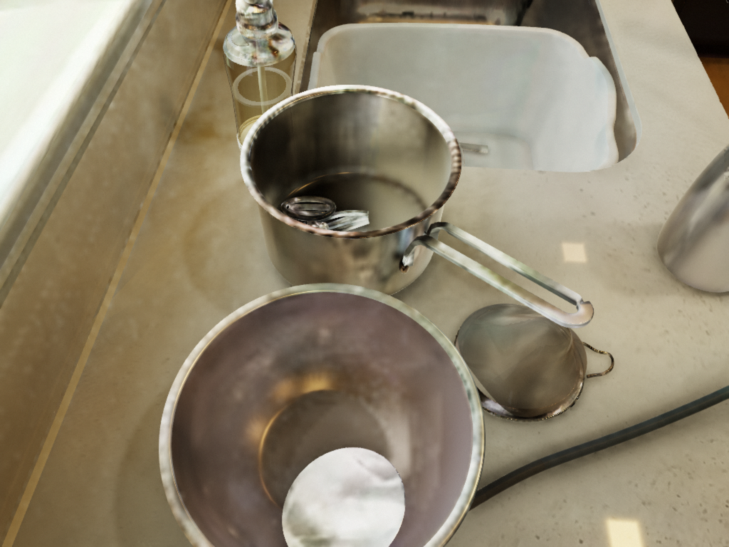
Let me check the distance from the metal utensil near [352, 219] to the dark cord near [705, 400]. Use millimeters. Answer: About 319mm.
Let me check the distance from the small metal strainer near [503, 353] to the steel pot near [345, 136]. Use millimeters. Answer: About 253mm.
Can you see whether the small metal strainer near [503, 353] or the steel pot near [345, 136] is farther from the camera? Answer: The steel pot.
